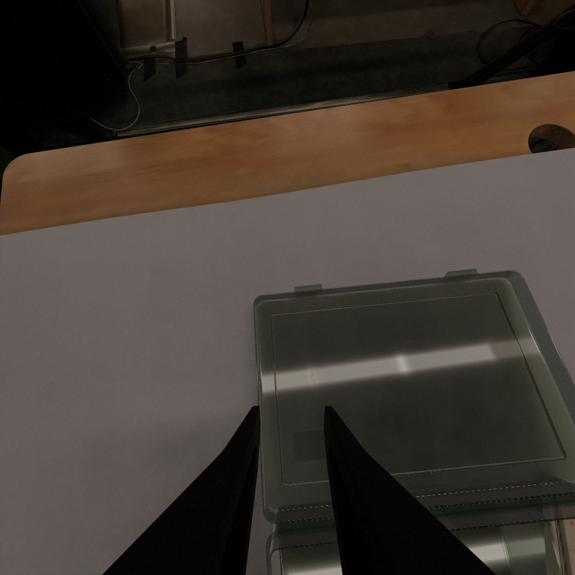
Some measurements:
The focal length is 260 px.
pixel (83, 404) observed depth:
19 cm
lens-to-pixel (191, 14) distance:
122 cm
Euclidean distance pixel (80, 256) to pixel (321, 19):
159 cm
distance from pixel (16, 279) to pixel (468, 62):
168 cm
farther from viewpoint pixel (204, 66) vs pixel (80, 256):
pixel (204, 66)
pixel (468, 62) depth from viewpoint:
113 cm
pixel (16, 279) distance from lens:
21 cm
